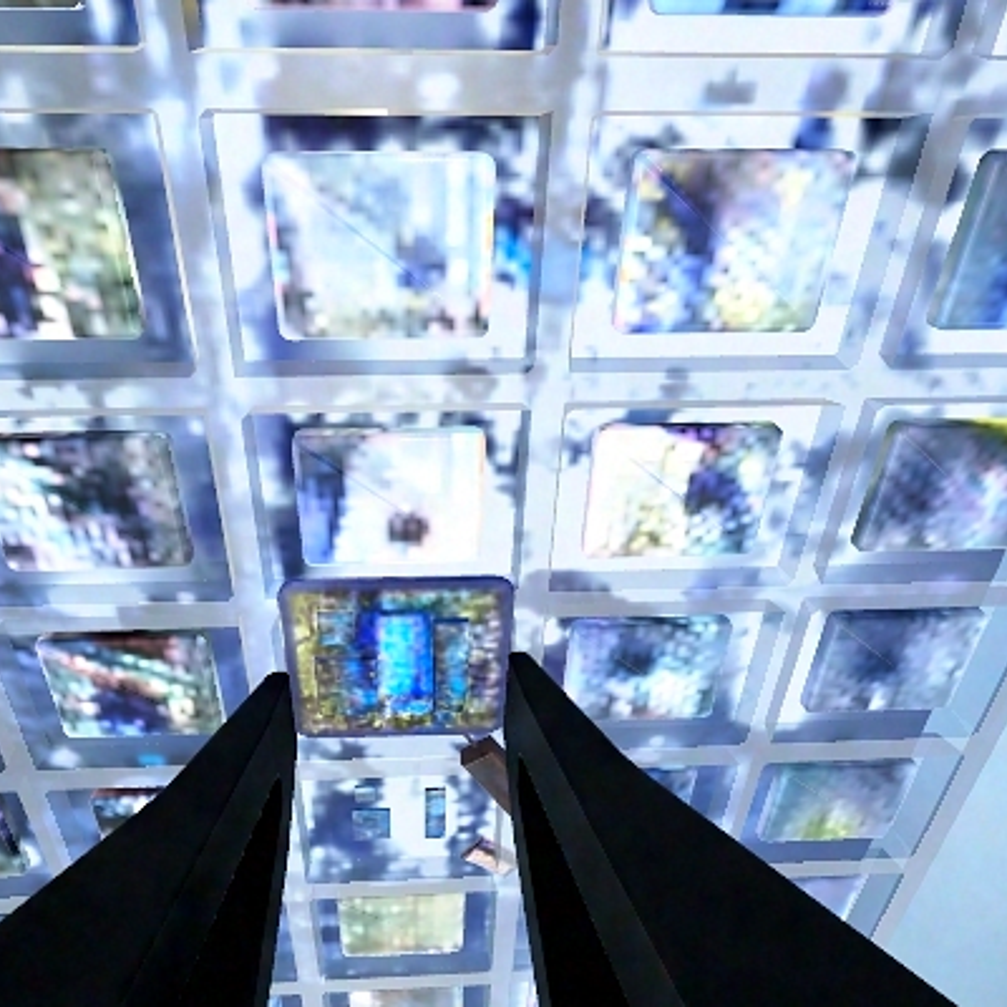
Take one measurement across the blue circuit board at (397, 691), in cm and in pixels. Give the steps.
Actual size ≈ 3.2 cm
Edge pixels: (292, 689), (505, 694)
Apparent size = √((505 − 292)² + (694 − 689)²) = 213 px
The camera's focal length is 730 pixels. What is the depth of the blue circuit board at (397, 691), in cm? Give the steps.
Depth = focal length × actual size / apparent size = 730 × 3.2 / 213 = 11.0 cm
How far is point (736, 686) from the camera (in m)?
0.158
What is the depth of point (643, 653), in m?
0.148
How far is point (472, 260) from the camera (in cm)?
10.8
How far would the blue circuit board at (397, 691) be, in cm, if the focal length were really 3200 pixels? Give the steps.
Depth = focal length × actual size / apparent size = 3200 × 3.2 / 213 = 48.1 cm
